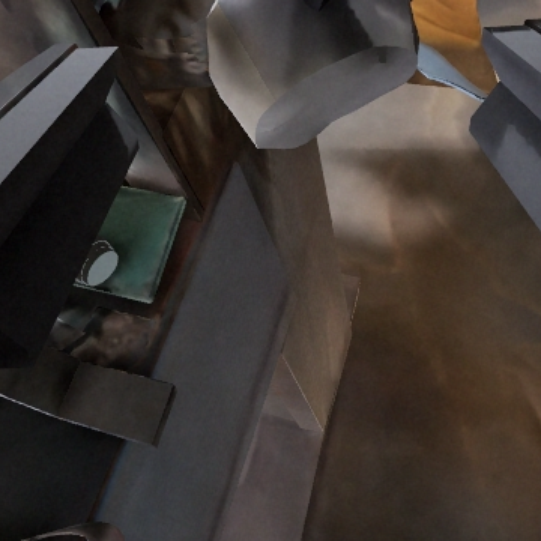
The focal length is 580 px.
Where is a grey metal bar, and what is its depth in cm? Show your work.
Pixel: (65, 380)
Opposite edges: (70, 421), (88, 362)
Size in pixels = sqrt((88 - 70)^2 + (421 - 362)^2) = 62 px
Actual size ≈ 3.8 cm
Distance = focal length * actual size / size in pixels = 580 * 3.8 / 62 = 35.5 cm
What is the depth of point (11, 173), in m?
0.061
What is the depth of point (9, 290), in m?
0.065
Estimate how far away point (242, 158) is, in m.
0.472
